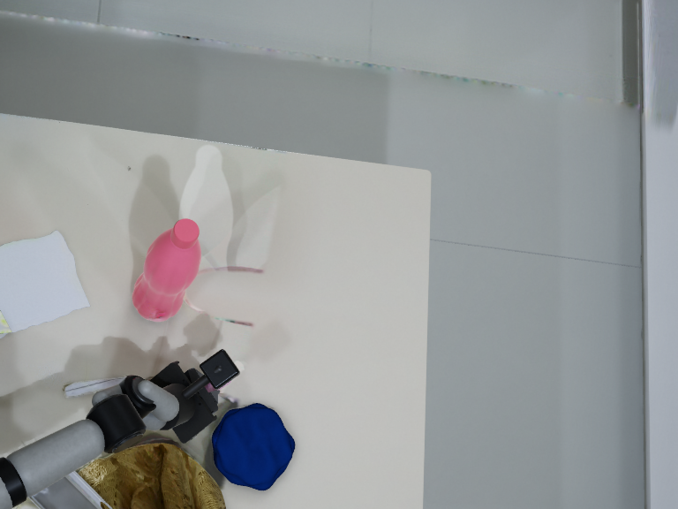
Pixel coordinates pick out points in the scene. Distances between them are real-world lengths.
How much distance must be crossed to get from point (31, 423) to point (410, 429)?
1.873 feet

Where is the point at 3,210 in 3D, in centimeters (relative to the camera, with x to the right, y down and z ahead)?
(-50.5, -6.6, 240.1)

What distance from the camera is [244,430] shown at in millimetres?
2347

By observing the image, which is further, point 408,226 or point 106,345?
point 408,226

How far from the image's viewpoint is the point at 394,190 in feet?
8.452

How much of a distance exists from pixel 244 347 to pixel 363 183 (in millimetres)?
347

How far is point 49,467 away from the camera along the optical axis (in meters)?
2.040

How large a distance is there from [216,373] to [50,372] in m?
0.285

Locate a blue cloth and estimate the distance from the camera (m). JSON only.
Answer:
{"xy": [237, 452], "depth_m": 2.329}

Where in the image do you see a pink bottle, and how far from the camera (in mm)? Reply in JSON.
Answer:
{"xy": [159, 280], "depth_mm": 2226}

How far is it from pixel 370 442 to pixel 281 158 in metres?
0.477

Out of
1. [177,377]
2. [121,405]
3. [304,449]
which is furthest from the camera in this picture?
[304,449]

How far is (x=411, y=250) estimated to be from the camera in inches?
100.25

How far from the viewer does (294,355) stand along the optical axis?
2435mm

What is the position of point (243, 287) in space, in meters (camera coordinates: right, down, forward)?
(-0.147, 0.051, 2.453)

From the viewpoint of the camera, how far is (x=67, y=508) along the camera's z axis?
7.437 ft

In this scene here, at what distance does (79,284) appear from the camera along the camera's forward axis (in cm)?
238.8

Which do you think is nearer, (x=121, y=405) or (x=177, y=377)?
(x=121, y=405)

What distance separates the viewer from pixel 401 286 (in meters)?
2.520
